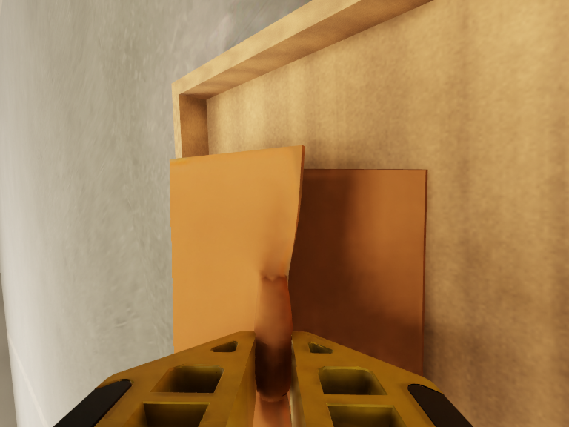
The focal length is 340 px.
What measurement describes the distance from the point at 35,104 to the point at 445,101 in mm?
805

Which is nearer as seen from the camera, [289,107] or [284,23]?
[284,23]

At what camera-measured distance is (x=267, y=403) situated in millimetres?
98

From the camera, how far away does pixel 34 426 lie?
3.630 ft

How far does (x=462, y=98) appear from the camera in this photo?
9.6 cm

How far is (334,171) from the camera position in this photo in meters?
0.128

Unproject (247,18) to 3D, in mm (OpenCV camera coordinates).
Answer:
(-20, -102, 176)

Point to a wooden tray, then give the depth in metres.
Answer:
(324, 28), 0.115 metres

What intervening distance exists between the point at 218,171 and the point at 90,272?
16.44 inches

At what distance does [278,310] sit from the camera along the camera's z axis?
84 mm

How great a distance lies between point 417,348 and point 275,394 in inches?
2.03

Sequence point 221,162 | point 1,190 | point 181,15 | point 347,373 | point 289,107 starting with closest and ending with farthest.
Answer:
point 347,373, point 221,162, point 289,107, point 181,15, point 1,190

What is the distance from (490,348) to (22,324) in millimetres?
1482

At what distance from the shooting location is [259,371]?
8.2 centimetres

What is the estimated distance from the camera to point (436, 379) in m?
0.108

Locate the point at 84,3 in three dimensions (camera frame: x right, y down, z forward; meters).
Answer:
(-0.227, -0.239, 0.383)

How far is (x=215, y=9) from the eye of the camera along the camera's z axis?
19.6 centimetres

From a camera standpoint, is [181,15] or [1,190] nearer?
[181,15]
